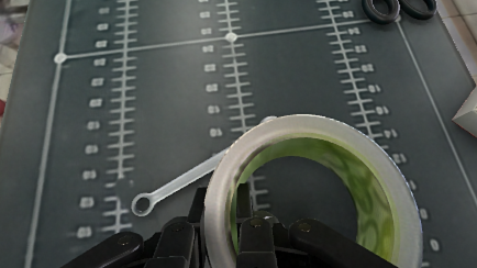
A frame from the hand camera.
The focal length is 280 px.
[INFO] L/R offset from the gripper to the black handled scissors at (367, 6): Right 13.0 centimetres.
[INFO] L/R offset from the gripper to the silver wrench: Left 4.1 centimetres.
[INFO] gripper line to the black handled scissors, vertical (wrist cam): Up 13.0 centimetres.
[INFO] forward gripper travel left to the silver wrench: 5.2 centimetres.
